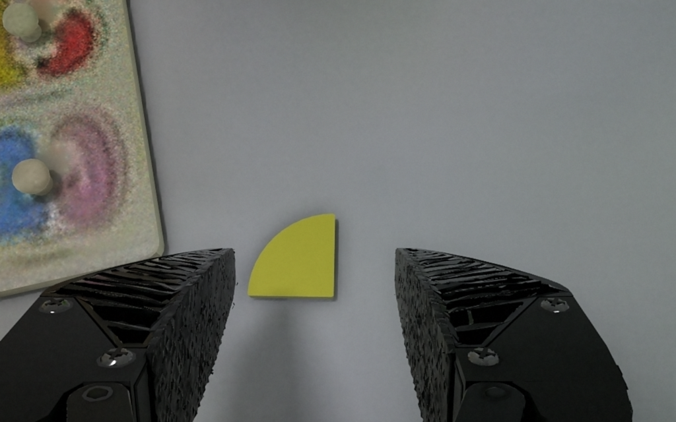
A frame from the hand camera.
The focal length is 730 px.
[INFO] the spot at pixel (257,265) fingertip range: 5 cm
[INFO] the spot at pixel (131,60) fingertip range: 11 cm
[INFO] the spot at pixel (289,284) fingertip range: 4 cm
